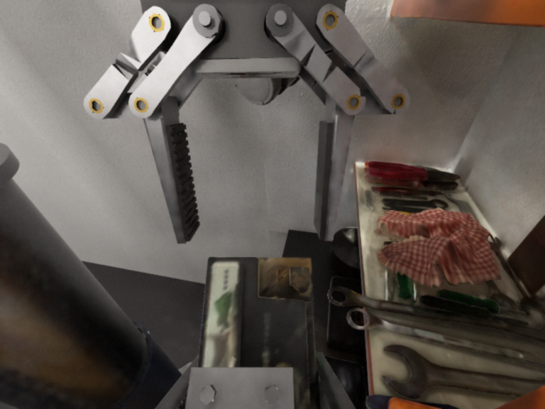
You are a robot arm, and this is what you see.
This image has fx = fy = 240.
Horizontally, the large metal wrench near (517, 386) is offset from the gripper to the right.
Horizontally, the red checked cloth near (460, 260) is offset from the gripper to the right.
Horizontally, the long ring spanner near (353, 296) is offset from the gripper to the right.
